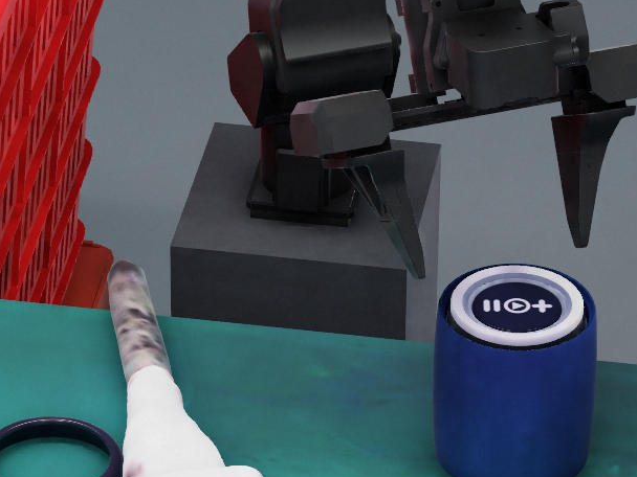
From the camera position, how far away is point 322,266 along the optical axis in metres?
2.48

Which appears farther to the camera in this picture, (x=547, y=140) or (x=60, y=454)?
(x=547, y=140)

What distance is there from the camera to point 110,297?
2409 mm

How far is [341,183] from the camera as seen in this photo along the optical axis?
8.222 feet

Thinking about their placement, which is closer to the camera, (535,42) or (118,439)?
(535,42)

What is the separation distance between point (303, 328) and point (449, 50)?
382mm

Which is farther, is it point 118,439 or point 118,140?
point 118,140

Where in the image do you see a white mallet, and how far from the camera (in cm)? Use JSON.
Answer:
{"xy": [176, 472], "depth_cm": 223.0}

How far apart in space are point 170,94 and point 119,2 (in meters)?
0.15

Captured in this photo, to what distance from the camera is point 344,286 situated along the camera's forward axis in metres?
2.48

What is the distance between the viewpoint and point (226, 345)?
239.8 cm

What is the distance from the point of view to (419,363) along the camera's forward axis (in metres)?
2.38

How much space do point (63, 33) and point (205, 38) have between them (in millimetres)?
961

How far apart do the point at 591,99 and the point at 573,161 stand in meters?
0.03

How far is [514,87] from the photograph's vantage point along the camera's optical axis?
2139mm

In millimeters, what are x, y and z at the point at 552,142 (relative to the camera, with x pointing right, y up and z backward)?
(201, 82, -3645)

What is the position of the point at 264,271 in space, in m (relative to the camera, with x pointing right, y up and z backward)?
(-0.032, -0.019, -2.485)

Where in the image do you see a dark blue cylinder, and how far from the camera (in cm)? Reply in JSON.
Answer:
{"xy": [514, 350], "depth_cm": 222.6}

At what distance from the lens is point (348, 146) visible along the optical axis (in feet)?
7.10
